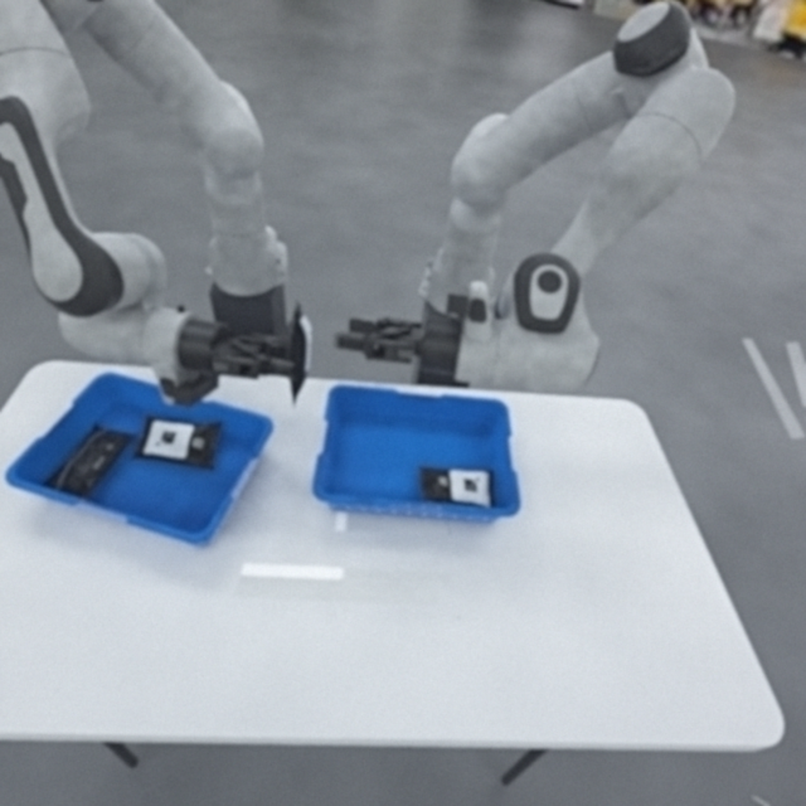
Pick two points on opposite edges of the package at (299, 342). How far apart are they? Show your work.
Actual size: about 12.1 cm
Edges: (299, 304), (299, 394)
Size in the image = 394 - 304 = 90 px
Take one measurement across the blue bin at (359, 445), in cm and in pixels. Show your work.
Actual size: about 31.8 cm
Edges: (322, 446), (512, 462)
Size in the image = sqrt((512 - 322)^2 + (462 - 446)^2) = 191 px
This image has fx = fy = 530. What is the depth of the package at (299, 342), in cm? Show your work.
Distance = focal length * actual size / size in the image = 530 * 12.1 / 90 = 71.3 cm
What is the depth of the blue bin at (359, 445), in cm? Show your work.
Distance = focal length * actual size / size in the image = 530 * 31.8 / 191 = 88.2 cm
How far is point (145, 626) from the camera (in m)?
0.718
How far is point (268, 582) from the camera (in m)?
0.775
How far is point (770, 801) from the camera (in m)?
1.351
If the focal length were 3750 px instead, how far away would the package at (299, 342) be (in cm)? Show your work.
Distance = focal length * actual size / size in the image = 3750 * 12.1 / 90 = 504.2 cm
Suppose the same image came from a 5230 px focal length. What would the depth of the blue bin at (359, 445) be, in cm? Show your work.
Distance = focal length * actual size / size in the image = 5230 * 31.8 / 191 = 870.8 cm
